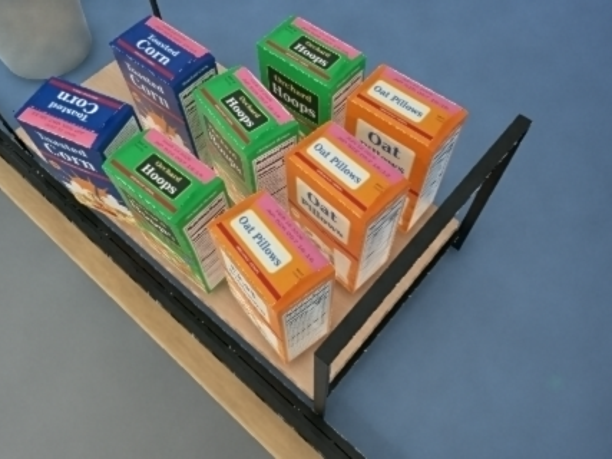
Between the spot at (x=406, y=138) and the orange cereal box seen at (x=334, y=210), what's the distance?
7cm

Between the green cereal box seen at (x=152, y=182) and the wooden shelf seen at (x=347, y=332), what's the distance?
16cm

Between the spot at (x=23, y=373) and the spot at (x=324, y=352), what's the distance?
118cm

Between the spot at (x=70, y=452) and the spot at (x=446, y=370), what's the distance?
99cm

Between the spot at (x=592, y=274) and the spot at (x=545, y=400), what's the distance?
13cm

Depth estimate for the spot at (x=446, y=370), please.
43cm

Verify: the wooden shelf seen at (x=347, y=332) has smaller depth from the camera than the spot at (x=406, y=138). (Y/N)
Y

